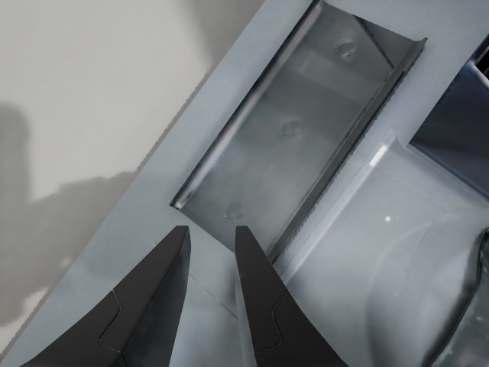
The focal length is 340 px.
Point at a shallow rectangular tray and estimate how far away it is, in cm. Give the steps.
Position in the image: (292, 112)
Opposite edges: (217, 240), (367, 20)
Apparent size = √((367 − 217)² + (240 − 20)²) = 266 px
True size ≈ 15.3 cm
Depth = focal length × true size ÷ apparent size = 340 × 15.3 ÷ 266 = 19.6 cm
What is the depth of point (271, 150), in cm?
19.4
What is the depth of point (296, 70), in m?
0.201
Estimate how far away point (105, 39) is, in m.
0.149
